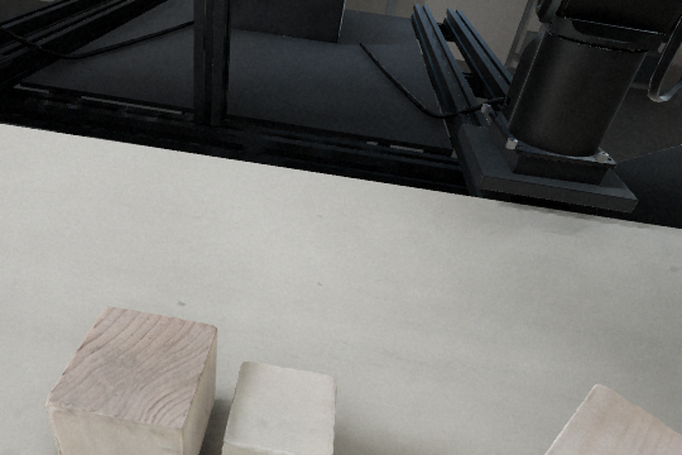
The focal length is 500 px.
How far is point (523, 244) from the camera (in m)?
0.373
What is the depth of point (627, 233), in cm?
40.3
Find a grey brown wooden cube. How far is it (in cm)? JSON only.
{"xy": [134, 378], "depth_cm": 18.2}
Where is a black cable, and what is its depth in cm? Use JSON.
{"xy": [446, 116], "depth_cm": 56.9}
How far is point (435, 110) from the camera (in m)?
0.620
